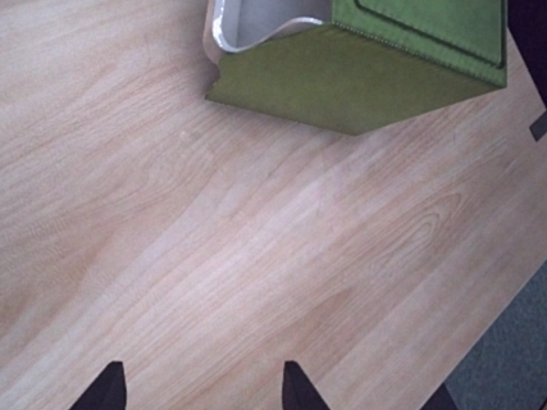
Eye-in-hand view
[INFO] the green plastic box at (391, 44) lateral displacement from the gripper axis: Right: 87mm.
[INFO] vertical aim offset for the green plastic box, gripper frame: Up: 69mm.
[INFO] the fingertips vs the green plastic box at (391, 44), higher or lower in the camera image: Lower.
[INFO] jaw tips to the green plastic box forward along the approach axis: 134mm.
